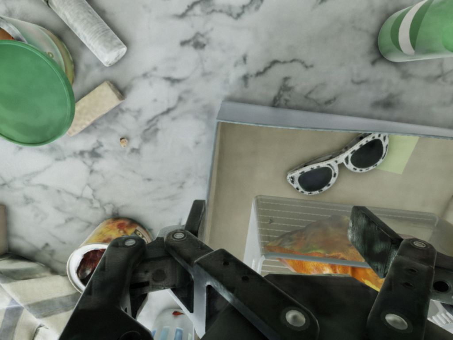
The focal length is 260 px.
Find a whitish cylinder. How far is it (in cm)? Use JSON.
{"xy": [90, 33], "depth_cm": 25.0}
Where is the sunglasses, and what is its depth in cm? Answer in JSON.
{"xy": [355, 159], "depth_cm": 29.6}
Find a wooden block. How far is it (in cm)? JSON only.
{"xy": [106, 101], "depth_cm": 28.5}
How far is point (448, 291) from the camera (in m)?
0.104
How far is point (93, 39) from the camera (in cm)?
25.1
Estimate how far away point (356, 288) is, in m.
0.087
